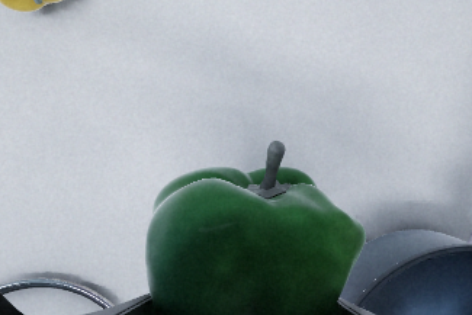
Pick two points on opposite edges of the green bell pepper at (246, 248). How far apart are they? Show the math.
True size: about 7.5 cm
Edges: (156, 195), (336, 302)
Apparent size = sqrt((336 - 156)^2 + (302 - 195)^2) = 209 px
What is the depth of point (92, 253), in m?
0.297
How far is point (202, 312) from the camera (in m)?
0.120
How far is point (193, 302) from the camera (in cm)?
11.9
